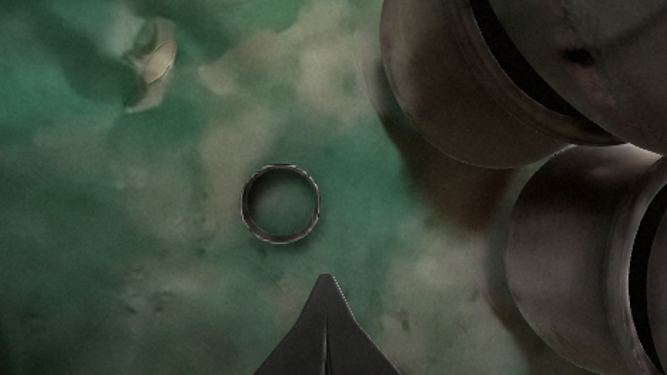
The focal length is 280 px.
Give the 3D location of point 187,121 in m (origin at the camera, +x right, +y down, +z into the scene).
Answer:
(-0.112, -0.050, 0.211)

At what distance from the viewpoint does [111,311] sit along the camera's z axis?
200 mm

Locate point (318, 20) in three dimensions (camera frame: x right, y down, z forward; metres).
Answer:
(-0.012, -0.137, 0.226)

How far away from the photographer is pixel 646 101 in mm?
77

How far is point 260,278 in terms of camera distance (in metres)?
0.22

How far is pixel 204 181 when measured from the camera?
213 millimetres

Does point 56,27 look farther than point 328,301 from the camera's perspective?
Yes

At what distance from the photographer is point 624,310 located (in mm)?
138

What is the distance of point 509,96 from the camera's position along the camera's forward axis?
0.12 meters

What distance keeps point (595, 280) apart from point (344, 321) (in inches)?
6.59

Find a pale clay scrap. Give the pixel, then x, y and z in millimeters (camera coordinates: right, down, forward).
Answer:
(163,57), at (-128, -98, 207)

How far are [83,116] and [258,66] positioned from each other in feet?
0.43

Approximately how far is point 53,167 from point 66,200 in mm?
25

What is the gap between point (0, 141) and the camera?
189 millimetres

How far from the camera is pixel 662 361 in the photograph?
0.13m

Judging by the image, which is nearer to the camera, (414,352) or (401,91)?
(401,91)

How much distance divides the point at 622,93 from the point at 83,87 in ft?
0.96

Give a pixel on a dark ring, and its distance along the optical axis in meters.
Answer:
(277, 240), 0.201 meters

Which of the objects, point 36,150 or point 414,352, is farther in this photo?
point 414,352
